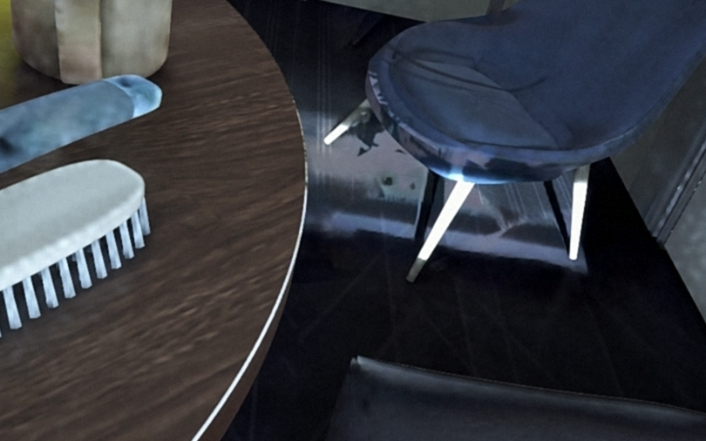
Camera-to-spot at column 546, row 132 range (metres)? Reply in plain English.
About 2.15 m from the camera.
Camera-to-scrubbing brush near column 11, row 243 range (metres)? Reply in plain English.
About 0.28 m from the camera.
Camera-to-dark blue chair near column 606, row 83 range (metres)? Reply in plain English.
About 2.10 m from the camera.
